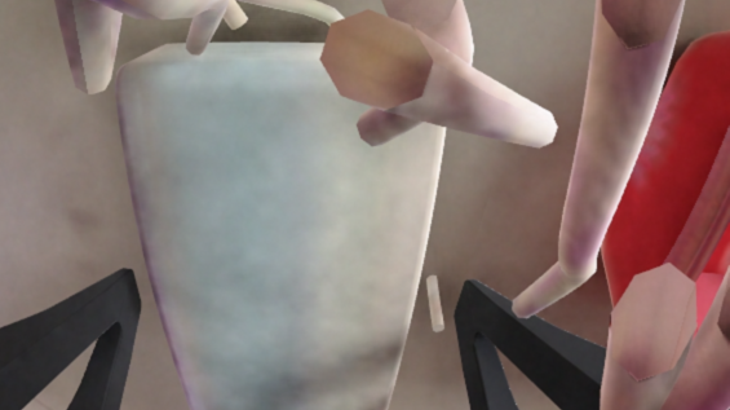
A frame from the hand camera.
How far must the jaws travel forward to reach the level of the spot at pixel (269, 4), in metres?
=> 0.008
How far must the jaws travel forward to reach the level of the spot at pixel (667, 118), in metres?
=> 0.011
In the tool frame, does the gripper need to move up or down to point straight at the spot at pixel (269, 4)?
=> up
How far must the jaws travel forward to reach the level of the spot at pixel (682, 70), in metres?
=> 0.013
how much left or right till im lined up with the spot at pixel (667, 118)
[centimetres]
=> right by 11.3
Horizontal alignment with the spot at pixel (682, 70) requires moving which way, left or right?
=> right
